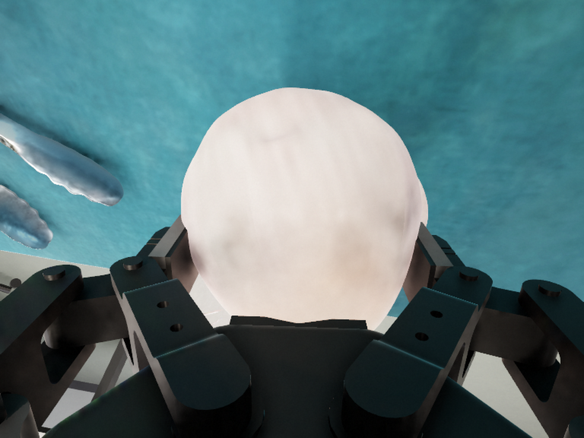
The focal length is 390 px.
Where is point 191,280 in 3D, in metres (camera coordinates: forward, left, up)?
(0.139, 0.036, -0.022)

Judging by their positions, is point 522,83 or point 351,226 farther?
point 522,83

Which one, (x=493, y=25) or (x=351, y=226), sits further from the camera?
(x=493, y=25)

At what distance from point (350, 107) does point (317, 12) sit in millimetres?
101

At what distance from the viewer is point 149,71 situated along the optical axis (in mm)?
242

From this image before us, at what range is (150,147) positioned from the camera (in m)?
0.29

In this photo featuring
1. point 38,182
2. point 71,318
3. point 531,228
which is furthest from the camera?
point 38,182

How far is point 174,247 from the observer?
0.12 metres

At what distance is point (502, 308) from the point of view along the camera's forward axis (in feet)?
0.33

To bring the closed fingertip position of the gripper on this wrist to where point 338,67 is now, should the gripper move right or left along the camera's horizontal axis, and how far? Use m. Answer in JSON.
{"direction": "right", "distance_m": 0.022}

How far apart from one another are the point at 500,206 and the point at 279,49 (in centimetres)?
18.4

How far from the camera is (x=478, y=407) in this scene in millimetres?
67

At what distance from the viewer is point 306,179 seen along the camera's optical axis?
108 mm

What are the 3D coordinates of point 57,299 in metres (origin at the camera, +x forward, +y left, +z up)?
(0.093, 0.056, -0.019)

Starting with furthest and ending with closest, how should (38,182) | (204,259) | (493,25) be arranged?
(38,182) → (493,25) → (204,259)

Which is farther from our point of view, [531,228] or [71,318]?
[531,228]

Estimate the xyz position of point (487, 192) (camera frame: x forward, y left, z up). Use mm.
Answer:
(267, -132, 18)

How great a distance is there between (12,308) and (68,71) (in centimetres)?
21.5

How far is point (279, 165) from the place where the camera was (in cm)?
11.2

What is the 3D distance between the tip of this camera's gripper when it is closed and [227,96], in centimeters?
13.1

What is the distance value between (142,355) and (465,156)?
0.738 feet

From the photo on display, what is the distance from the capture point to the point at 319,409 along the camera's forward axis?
0.217 feet

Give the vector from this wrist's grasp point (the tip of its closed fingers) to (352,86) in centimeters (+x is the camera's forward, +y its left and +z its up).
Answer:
(7.0, -3.1, 8.3)

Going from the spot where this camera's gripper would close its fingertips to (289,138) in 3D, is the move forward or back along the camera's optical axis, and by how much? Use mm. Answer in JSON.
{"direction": "back", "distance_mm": 40}

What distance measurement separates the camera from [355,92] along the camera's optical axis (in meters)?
0.23

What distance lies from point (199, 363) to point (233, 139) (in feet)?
0.26
